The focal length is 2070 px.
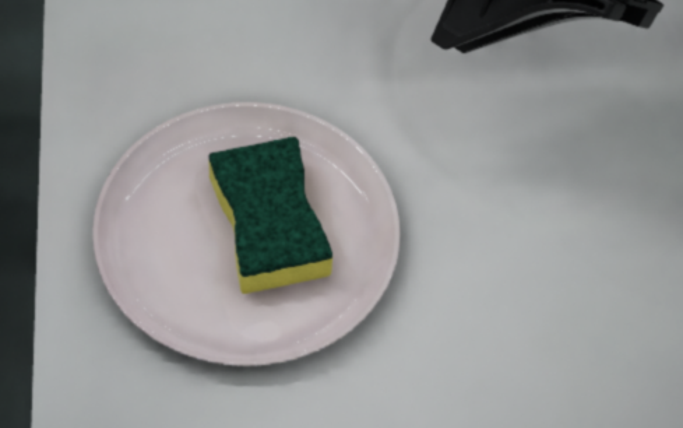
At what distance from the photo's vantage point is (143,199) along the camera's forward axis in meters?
1.278

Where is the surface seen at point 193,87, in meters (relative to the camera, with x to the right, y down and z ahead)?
(-0.095, -0.081, 1.328)

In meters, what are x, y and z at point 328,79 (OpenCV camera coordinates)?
(-0.008, -0.087, 1.336)

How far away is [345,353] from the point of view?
1.260 meters

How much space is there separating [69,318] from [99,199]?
7.7 centimetres

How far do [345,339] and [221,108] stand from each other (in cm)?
17.4

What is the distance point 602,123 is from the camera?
1327mm

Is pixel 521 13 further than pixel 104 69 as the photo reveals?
No

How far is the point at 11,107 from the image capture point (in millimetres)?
2226

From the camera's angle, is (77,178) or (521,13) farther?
(77,178)

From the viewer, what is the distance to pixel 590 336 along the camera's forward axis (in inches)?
49.00

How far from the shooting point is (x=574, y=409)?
1.218 metres

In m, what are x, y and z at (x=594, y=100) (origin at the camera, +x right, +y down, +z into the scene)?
(0.163, -0.074, 1.336)

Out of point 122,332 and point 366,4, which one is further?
point 366,4

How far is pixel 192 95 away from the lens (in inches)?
52.16

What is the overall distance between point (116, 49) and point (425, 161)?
8.46 inches

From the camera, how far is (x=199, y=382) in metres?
1.217

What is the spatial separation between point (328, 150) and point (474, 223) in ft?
0.336

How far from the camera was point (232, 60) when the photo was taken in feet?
4.398

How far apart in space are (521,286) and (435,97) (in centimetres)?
14.7

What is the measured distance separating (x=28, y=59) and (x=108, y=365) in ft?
3.577
